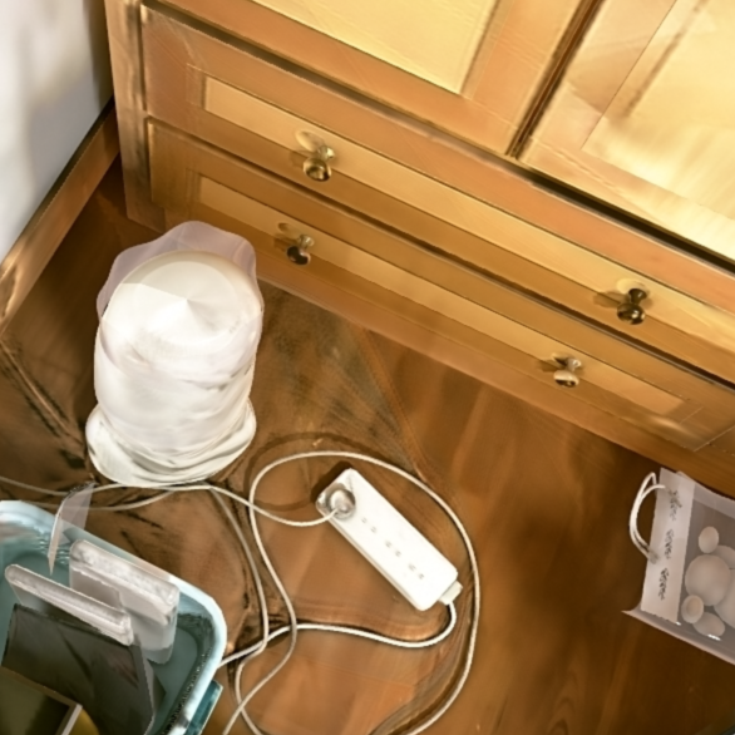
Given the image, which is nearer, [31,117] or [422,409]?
[31,117]

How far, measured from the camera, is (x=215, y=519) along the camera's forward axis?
135.8 centimetres

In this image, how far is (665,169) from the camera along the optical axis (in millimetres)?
919

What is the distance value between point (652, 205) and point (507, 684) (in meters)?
0.668

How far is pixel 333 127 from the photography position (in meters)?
1.065

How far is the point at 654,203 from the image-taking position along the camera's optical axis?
96.7 cm

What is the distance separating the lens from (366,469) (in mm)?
1413

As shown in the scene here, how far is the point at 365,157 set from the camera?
1.086 metres

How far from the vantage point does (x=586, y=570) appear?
1.413 meters

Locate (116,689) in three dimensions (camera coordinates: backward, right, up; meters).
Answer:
(-1.087, -0.257, -0.329)

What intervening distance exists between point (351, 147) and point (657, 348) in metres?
0.408

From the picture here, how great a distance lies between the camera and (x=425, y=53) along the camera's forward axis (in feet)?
2.990

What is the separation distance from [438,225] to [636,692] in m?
0.667

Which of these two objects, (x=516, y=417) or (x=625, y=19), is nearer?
(x=625, y=19)

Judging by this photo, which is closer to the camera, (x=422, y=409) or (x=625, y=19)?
(x=625, y=19)

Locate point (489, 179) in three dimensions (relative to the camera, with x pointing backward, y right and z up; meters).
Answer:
(-1.036, 0.119, 0.183)

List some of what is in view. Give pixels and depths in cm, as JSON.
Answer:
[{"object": "tall white wrapped roll", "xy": [178, 407], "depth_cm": 103.9}, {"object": "white power strip", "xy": [393, 542], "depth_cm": 135.5}]

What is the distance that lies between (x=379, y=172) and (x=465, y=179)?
99mm
